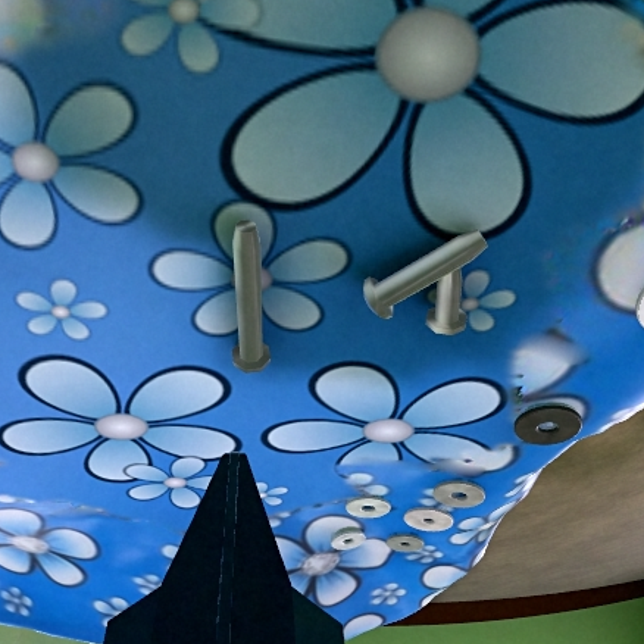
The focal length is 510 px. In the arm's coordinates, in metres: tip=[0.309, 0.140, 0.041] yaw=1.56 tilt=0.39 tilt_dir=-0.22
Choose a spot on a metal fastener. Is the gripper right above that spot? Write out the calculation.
Metal fastener: pixel (244, 250)
Where the gripper would land: (250, 330)
Error right in the image ≈ -0.001 m
Error up in the image ≈ 0.020 m
Image right, in the arm's axes = (cos(yaw), sin(yaw)) = (cos(1.56), sin(1.56)) = (0.011, 1.000)
Image up, in the arm's axes = (-sin(yaw), cos(yaw)) = (-1.000, 0.011)
Move = error right × image right + error up × image up = -0.001 × (0.011, 1.000) + 0.020 × (-1.000, 0.011) = (-0.020, -0.001) m
Target = tip + move = (0.309, 0.140) + (-0.020, -0.001) = (0.289, 0.139) m
Distance to move = √((-0.020)² + (-0.001)²) = 0.02002 m
Lined up (within 0.02 m)? 0.02002 ≥ 0.02, so no
